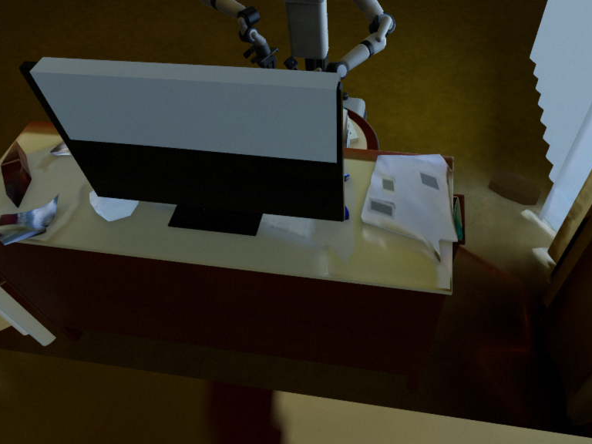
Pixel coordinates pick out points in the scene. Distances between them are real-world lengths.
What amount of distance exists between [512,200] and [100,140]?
6.425 ft

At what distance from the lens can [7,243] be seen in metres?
1.503

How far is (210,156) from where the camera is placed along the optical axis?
1.265m

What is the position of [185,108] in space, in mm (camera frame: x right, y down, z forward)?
(-249, -257, 1136)

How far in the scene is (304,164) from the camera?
1.218 metres

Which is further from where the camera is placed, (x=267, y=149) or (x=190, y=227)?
(x=190, y=227)

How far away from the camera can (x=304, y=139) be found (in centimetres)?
112.5

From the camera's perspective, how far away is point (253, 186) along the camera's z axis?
1327mm

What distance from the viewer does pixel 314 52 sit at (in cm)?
224.4

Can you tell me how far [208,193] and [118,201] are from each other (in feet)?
1.039

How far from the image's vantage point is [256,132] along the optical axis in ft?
3.751

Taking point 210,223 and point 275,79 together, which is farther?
point 210,223

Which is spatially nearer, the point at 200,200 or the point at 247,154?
the point at 247,154

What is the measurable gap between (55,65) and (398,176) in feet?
3.149

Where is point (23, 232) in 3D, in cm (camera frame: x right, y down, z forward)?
(-79.2, 3.0, 149.3)

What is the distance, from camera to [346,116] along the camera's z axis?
182.1 centimetres

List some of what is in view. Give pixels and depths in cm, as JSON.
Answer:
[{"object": "crumpled packet", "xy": [8, 227], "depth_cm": 146.9}, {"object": "dark red box", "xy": [13, 184], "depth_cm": 157.2}, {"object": "large flat rectangular panel", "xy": [82, 103], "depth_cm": 119.5}, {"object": "brown flat block", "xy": [515, 191], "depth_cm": 238.2}, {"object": "white printed papers", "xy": [418, 214], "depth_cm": 142.6}]

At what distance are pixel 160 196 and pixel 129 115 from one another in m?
0.308
